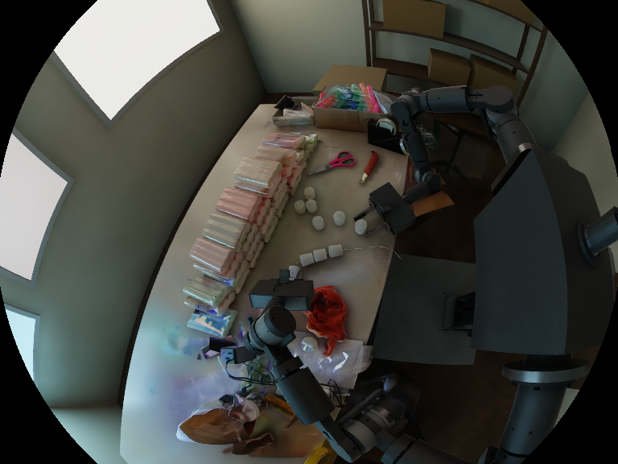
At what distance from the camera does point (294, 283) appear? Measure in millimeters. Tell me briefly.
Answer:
Estimated at 563 millimeters.
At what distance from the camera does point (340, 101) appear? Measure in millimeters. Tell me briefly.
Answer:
Estimated at 788 millimeters.
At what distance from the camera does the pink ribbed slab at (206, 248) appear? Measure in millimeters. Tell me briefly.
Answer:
Estimated at 646 millimeters.
